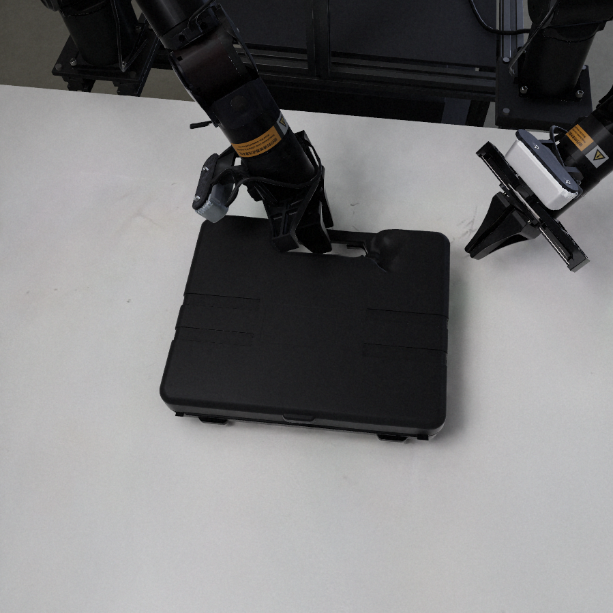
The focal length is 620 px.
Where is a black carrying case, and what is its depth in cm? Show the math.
Pixel: (378, 355)
Opposite edges: (177, 317), (447, 339)
Apparent span = √((447 − 177)² + (339 − 317)²) = 271 px
Actual span ≈ 26.9 cm
Distance from the camera = focal length × actual span / apparent span = 620 × 26.9 / 271 = 61.5 cm
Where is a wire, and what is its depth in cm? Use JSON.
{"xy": [487, 27], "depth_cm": 92.4}
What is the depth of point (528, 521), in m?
0.572
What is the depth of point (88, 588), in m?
0.549
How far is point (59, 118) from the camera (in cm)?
82.1
